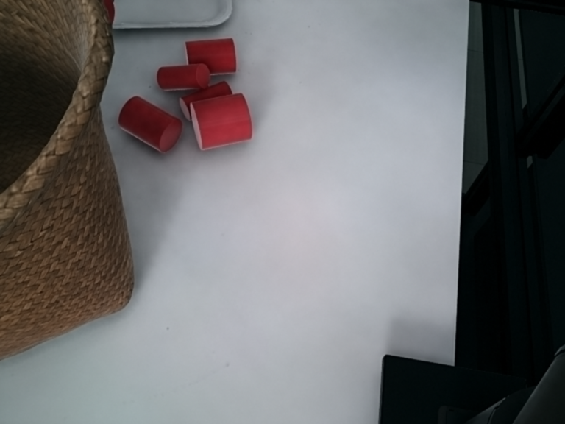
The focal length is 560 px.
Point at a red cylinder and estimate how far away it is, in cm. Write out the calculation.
Pixel: (202, 51)
Edge pixels: (186, 59), (235, 55)
Size in pixels = sqrt((235 - 186)^2 + (59 - 55)^2) = 49 px
Real size ≈ 4.9 cm
Distance from the camera = focal length * real size / size in pixels = 560 * 4.9 / 49 = 56.0 cm
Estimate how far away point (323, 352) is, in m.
0.46
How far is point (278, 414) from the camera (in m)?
0.43
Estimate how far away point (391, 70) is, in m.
0.62
